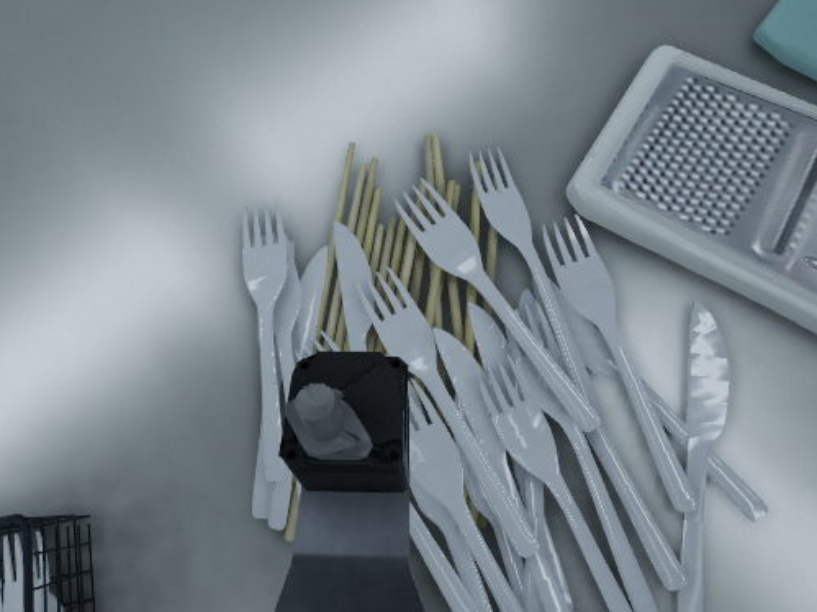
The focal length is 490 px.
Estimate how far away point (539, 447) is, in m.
0.248
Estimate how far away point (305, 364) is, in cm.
11.5
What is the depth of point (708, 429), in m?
0.244
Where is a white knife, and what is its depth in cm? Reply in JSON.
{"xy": [709, 388], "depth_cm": 24.8}
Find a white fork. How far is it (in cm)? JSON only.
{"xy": [577, 280], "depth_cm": 27.2}
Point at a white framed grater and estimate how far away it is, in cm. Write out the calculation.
Pixel: (726, 192)
Endpoints: (721, 284), (813, 105)
Size in pixels = √((813 - 721)² + (284 - 105)²) = 201 px
True size ≈ 11.0 cm
Distance = focal length · true size / size in pixels = 490 · 11.0 / 201 = 26.8 cm
